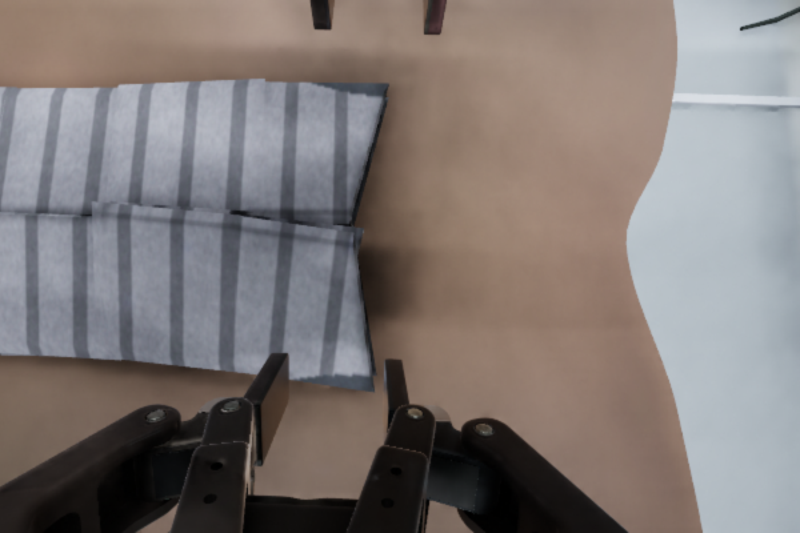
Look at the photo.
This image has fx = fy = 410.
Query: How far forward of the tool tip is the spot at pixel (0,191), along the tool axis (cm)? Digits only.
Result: 6.9
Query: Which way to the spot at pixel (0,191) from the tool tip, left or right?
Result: left
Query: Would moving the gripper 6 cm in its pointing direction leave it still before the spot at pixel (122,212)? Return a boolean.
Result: false
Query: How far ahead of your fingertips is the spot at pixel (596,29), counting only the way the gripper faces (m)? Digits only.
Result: 0.114
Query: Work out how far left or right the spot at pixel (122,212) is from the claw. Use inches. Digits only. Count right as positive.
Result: -4.2
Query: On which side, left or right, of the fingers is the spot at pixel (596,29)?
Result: right
